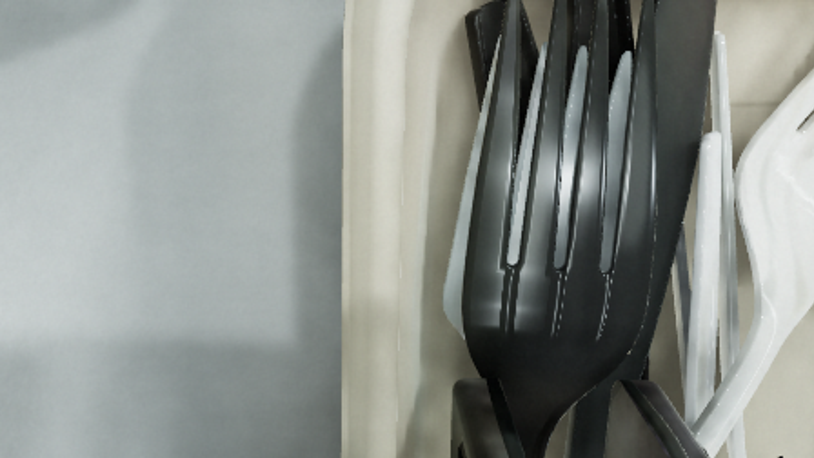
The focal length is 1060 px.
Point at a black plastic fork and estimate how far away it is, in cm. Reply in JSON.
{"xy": [542, 311], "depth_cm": 15.8}
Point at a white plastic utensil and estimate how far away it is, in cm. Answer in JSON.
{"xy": [696, 324], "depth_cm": 17.2}
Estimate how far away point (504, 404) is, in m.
0.155
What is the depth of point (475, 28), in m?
0.158
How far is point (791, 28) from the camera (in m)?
0.177
